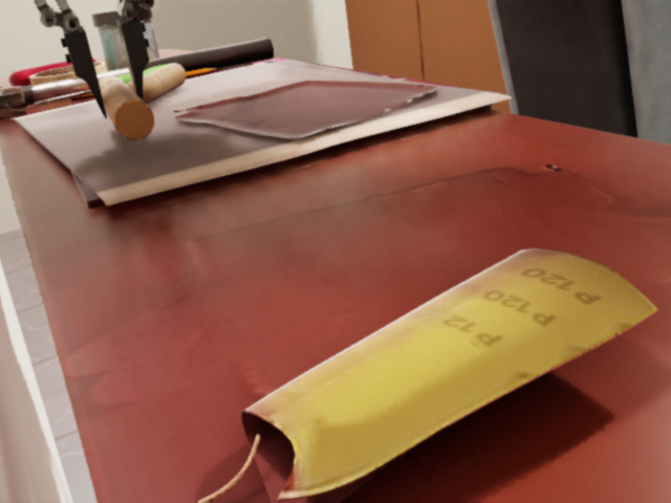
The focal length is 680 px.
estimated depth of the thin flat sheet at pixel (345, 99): 49.8 cm
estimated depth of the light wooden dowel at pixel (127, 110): 39.4 cm
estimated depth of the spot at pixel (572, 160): 33.4 cm
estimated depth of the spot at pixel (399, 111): 44.7 cm
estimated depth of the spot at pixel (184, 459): 16.7 cm
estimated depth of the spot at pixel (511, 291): 18.4 cm
